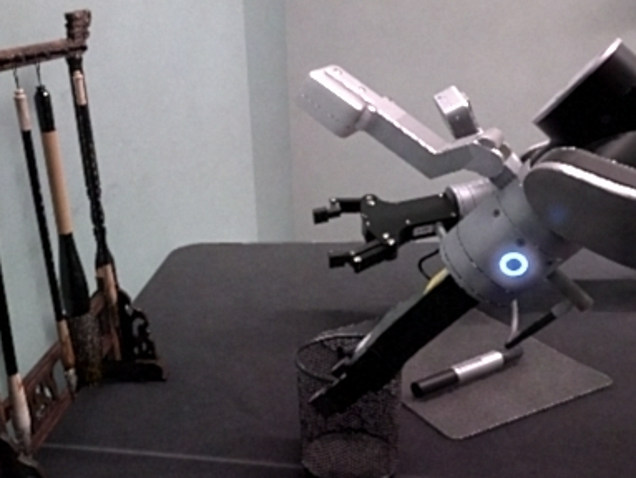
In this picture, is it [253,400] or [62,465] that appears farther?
[253,400]

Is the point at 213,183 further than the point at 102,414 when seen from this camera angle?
Yes

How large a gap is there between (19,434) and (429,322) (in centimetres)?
29.6

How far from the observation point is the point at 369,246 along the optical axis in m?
0.759

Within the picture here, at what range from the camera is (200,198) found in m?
1.316

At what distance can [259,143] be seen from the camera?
6.670ft

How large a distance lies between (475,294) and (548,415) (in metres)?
0.280

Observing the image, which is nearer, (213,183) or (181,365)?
(181,365)

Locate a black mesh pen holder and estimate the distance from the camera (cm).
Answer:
[342, 473], 56.6 cm

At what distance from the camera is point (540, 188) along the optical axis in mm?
378

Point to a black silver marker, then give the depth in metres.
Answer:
(477, 364), 0.705 metres

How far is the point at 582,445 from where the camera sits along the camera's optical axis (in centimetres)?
61.3

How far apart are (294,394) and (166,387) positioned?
133 millimetres

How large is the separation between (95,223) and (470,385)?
1.301 ft

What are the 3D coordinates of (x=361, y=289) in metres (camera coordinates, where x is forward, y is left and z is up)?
(0.935, -0.055, -0.067)

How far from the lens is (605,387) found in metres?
0.700

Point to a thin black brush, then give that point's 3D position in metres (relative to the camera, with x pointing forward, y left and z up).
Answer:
[44,234], at (0.517, 0.209, 0.003)

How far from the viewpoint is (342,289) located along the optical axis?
0.937m

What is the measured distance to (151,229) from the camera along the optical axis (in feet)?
3.348

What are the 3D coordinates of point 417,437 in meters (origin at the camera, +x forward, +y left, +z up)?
(0.624, -0.086, -0.174)
